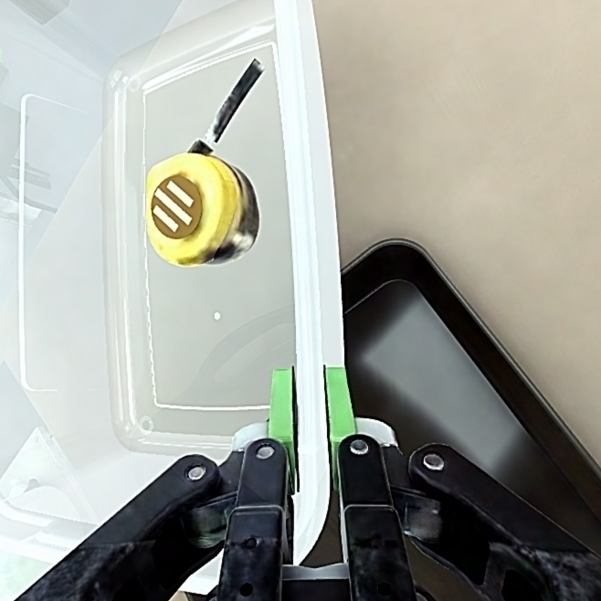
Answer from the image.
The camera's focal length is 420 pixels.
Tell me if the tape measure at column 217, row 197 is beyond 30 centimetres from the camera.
No
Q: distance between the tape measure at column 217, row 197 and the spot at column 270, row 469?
16.4 centimetres or so.
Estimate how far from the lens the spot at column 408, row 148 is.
30.3 centimetres, roughly.
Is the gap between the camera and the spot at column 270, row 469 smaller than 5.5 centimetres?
No
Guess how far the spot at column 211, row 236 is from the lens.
I'd say 23.6 centimetres.
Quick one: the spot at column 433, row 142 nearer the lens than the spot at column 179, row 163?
No
